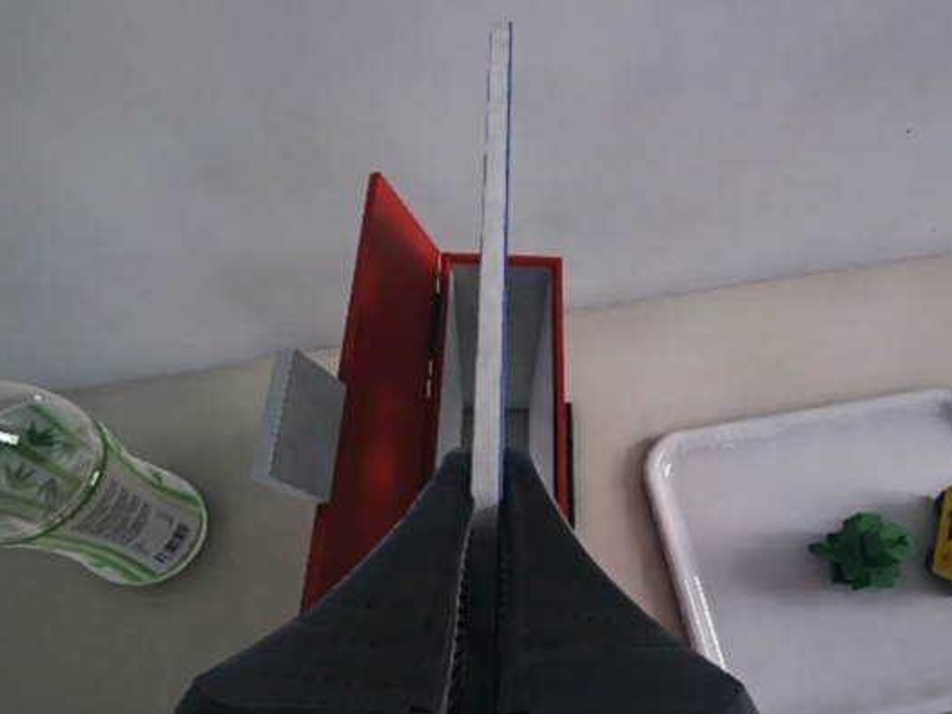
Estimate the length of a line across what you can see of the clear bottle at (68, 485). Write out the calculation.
Real size ≈ 6.7 cm
Edge pixels: (49, 550), (90, 413)
Apparent size = √((90 - 49)² + (550 - 413)²) = 143 px
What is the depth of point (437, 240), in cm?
40.5
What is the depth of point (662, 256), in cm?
47.5
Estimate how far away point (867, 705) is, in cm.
39.1
